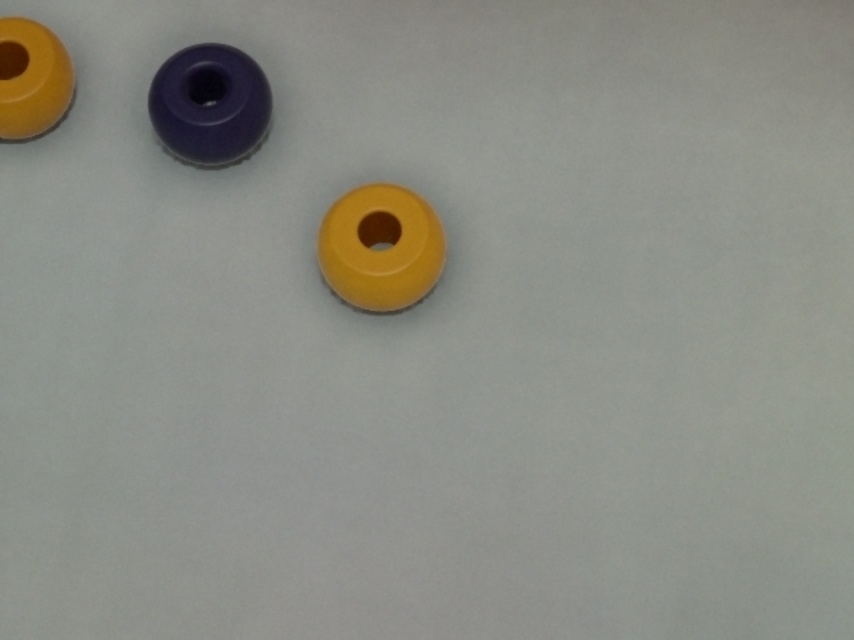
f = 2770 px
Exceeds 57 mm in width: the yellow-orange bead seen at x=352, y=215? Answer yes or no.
no
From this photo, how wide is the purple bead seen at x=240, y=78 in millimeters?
31 mm
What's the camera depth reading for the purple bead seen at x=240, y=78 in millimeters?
684 mm
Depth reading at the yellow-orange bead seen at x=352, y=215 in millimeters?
669 mm
